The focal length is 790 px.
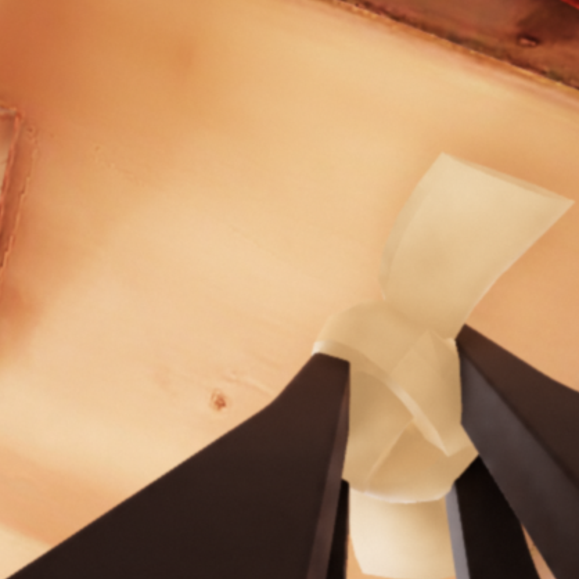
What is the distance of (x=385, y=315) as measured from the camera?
96 millimetres

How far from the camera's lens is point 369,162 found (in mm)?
126

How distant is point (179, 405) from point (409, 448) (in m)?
0.06

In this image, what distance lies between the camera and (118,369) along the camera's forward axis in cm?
14.7

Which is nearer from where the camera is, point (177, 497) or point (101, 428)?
point (177, 497)

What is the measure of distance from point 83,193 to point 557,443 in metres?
0.10

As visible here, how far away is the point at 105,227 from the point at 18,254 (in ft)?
0.06

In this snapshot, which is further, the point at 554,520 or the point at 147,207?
the point at 147,207

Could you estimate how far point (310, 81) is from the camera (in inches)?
4.91

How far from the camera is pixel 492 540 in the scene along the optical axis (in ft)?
0.31

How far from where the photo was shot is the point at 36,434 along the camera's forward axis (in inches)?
6.10

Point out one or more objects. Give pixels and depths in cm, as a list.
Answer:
- loose tan knot (413, 449): 10.2 cm

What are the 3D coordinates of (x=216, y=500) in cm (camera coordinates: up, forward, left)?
(-1.5, 5.9, 0.5)

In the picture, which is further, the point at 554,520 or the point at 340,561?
the point at 340,561

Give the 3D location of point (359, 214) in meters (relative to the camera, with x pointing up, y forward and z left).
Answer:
(0.012, 0.128, -0.011)

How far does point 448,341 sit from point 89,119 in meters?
0.07

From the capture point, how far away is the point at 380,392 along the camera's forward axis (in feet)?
0.32

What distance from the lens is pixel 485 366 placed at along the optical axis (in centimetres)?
8.6
